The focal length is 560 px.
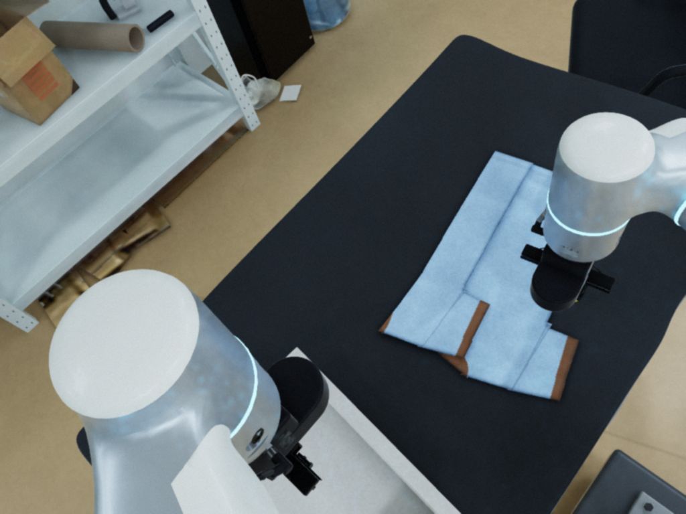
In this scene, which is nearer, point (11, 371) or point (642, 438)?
point (642, 438)

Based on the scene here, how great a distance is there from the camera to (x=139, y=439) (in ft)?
1.100

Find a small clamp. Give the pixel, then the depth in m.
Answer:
(128,8), 1.940 m

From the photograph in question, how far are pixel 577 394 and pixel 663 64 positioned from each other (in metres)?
1.117

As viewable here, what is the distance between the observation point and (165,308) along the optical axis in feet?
1.111

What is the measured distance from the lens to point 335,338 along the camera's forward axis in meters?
1.000

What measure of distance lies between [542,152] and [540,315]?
1.166 ft

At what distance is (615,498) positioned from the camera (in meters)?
1.319

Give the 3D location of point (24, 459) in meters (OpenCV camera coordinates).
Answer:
(-1.025, 0.652, 1.817)

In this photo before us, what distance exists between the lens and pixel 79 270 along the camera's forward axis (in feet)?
7.111

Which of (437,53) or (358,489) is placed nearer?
(358,489)

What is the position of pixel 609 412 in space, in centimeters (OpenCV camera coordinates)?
(40.4, 23.6, 85.6)

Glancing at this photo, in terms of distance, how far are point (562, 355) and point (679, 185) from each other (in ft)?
1.197

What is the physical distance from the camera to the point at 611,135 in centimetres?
60.9

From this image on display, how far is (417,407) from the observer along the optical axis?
2.993 feet

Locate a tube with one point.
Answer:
(67, 32)

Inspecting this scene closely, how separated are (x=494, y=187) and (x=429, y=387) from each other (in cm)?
41.0

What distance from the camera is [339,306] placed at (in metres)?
1.030

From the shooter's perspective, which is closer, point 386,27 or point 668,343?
point 668,343
